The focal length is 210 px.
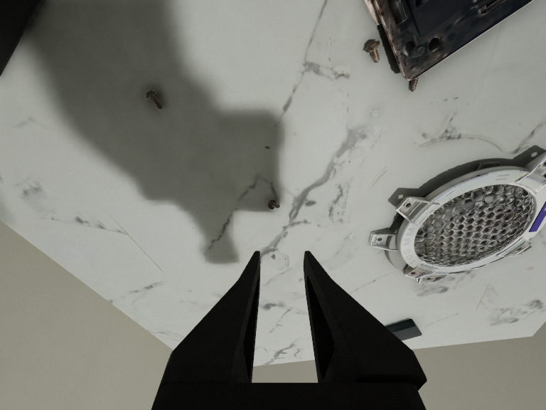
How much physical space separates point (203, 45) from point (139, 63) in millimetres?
39

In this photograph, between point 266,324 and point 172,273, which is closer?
point 172,273

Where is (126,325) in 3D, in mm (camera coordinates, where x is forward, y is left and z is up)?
(1097, 782, -645)

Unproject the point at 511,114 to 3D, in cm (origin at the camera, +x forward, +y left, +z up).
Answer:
(13.1, -15.3, 5.8)

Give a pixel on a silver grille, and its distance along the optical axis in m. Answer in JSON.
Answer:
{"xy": [390, 245], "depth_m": 0.189}

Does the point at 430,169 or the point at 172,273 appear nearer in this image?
the point at 430,169

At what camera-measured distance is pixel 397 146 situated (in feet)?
0.470

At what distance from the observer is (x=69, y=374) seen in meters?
0.826

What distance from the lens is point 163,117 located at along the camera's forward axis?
0.133m

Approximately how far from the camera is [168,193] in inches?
6.54

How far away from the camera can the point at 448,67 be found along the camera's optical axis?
0.117 metres

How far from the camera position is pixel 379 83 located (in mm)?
122

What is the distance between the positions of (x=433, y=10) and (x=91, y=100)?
7.60 inches

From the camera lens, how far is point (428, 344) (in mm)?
320

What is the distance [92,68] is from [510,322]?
0.516 metres

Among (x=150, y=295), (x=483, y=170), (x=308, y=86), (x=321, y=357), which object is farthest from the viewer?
(x=150, y=295)

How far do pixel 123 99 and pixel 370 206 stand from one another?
19.3cm

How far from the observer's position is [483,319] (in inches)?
10.84
